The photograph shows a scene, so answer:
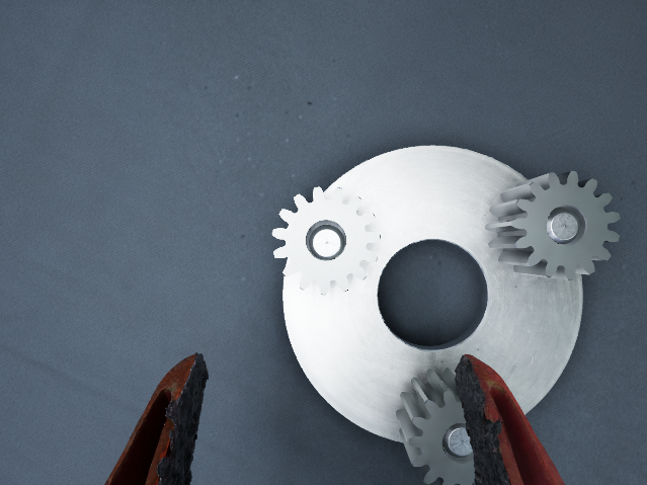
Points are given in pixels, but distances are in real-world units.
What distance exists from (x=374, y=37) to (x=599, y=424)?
0.214 metres

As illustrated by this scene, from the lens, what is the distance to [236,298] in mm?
181

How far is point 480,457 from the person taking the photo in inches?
3.40

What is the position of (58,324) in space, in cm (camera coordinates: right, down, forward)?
(-12.6, 3.9, 18.2)

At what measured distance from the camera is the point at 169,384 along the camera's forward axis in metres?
0.092

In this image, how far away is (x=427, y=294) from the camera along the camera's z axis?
0.589 feet

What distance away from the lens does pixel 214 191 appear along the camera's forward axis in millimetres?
182

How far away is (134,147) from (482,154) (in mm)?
164

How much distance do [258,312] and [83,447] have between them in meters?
0.105

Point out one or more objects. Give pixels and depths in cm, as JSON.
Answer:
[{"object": "silver planetary gear", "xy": [337, 267], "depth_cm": 14.6}]

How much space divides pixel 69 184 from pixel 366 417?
0.177 metres

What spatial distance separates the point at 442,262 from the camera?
18.0 cm

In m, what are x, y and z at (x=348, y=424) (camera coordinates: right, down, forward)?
(0.012, 0.087, 0.179)

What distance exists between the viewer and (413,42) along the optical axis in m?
0.181

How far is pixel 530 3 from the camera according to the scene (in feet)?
0.592
